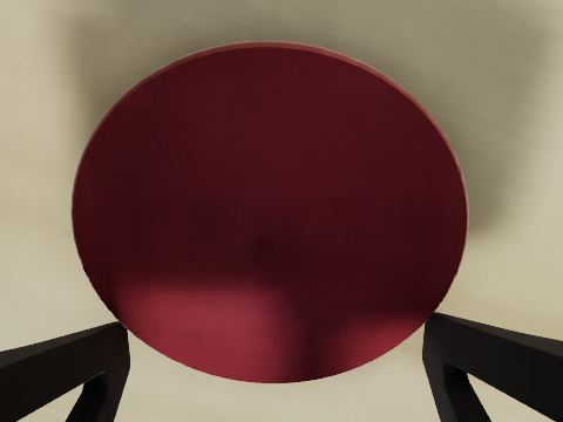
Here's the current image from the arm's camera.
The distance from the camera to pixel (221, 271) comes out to four inches.
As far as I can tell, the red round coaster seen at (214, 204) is four inches from the camera.
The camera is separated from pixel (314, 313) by four inches.
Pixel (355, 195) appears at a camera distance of four inches.
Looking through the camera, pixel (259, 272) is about four inches away.
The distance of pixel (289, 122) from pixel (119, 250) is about two inches.
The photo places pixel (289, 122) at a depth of three inches.
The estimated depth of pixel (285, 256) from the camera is four inches.
